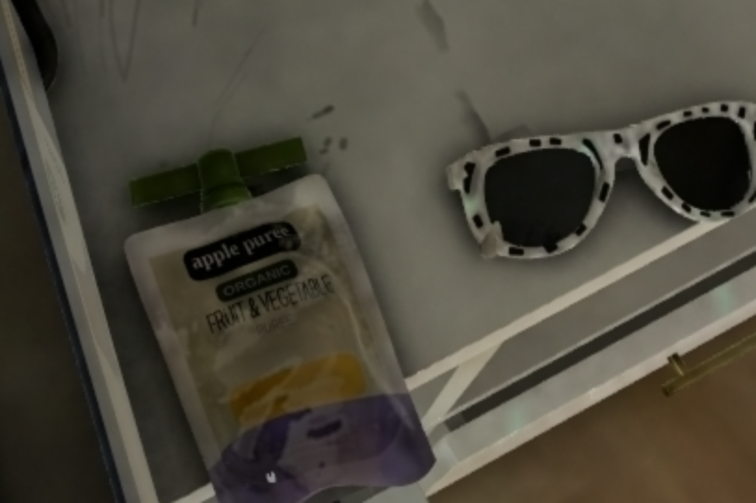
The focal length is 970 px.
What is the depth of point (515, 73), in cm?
38.3
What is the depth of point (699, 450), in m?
0.913
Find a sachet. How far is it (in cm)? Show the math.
Location: (255, 336)
Endpoints: (204, 152), (333, 500)
Size in the image = sqrt((333 - 204)^2 + (500 - 152)^2) = 371 px
Physical size ≈ 12.9 cm
Distance from the camera = focal length * physical size / size in the image = 970 * 12.9 / 371 = 33.7 cm
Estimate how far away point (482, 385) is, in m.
0.535
